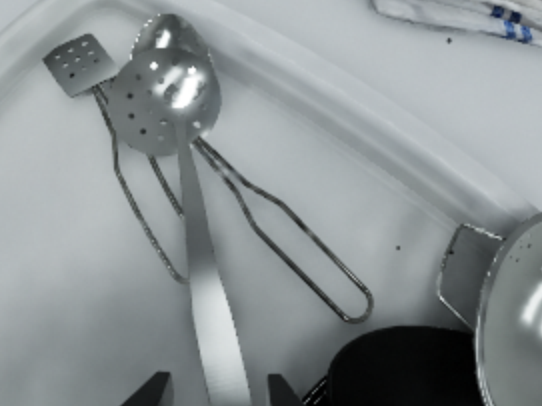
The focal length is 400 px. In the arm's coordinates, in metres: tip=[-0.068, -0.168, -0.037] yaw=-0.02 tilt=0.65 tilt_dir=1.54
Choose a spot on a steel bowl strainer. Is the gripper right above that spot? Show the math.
Steel bowl strainer: at (531, 363)
Spot straight below the gripper: (224, 378)
Error right in the picture ≈ 0.133 m
Error up in the picture ≈ -0.006 m, ignoring height (the point only appears above the landing spot because of the viewpoint)
Picture right, in the arm's axes = (cos(yaw), sin(yaw)) = (cos(-0.02), sin(-0.02)) = (1.000, -0.020)
Picture up, in the arm's axes = (-sin(yaw), cos(yaw)) = (0.020, 1.000)
Move = error right · picture right + error up · picture up = 0.133 · (1.000, -0.020) + (-0.006) · (0.020, 1.000) = (0.133, -0.009) m
Goal = tip + move = (-0.068, -0.168) + (0.133, -0.009) = (0.065, -0.177) m
Distance to move = √(0.133² + (-0.009)²) = 0.133 m
Lined up (within 0.02 m)? 0.133 ≥ 0.02, so no
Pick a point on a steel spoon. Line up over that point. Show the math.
Steel spoon: at (209, 295)
Spot straight below the gripper: (224, 378)
Error right in the picture ≈ -0.007 m
Error up in the picture ≈ 0.032 m
Picture right, in the arm's axes = (cos(yaw), sin(yaw)) = (cos(-0.02), sin(-0.02)) = (1.000, -0.020)
Picture up, in the arm's axes = (-sin(yaw), cos(yaw)) = (0.020, 1.000)
Move = error right · picture right + error up · picture up = -0.007 · (1.000, -0.020) + 0.032 · (0.020, 1.000) = (-0.006, 0.032) m
Goal = tip + move = (-0.068, -0.168) + (-0.006, 0.032) = (-0.074, -0.136) m
Distance to move = √((-0.006)² + 0.032²) = 0.033 m
Already lined up (within 0.02 m)? 0.033 ≥ 0.02, so no
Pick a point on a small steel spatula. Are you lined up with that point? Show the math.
Small steel spatula: at (77, 81)
Spot straight below the gripper: (224, 378)
Error right in the picture ≈ -0.079 m
Error up in the picture ≈ 0.133 m
Picture right, in the arm's axes = (cos(yaw), sin(yaw)) = (cos(-0.02), sin(-0.02)) = (1.000, -0.020)
Picture up, in the arm's axes = (-sin(yaw), cos(yaw)) = (0.020, 1.000)
Move = error right · picture right + error up · picture up = -0.079 · (1.000, -0.020) + 0.133 · (0.020, 1.000) = (-0.076, 0.135) m
Goal = tip + move = (-0.068, -0.168) + (-0.076, 0.135) = (-0.144, -0.033) m
Distance to move = √((-0.076)² + 0.135²) = 0.155 m
Lined up (within 0.02 m)? 0.155 ≥ 0.02, so no
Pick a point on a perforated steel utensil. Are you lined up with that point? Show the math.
Perforated steel utensil: at (139, 95)
Spot straight below the gripper: (224, 378)
Error right in the picture ≈ -0.041 m
Error up in the picture ≈ 0.118 m
Picture right, in the arm's axes = (cos(yaw), sin(yaw)) = (cos(-0.02), sin(-0.02)) = (1.000, -0.020)
Picture up, in the arm's axes = (-sin(yaw), cos(yaw)) = (0.020, 1.000)
Move = error right · picture right + error up · picture up = -0.041 · (1.000, -0.020) + 0.118 · (0.020, 1.000) = (-0.039, 0.119) m
Goal = tip + move = (-0.068, -0.168) + (-0.039, 0.119) = (-0.107, -0.049) m
Distance to move = √((-0.039)² + 0.119²) = 0.125 m
Lined up (within 0.02 m)? 0.125 ≥ 0.02, so no
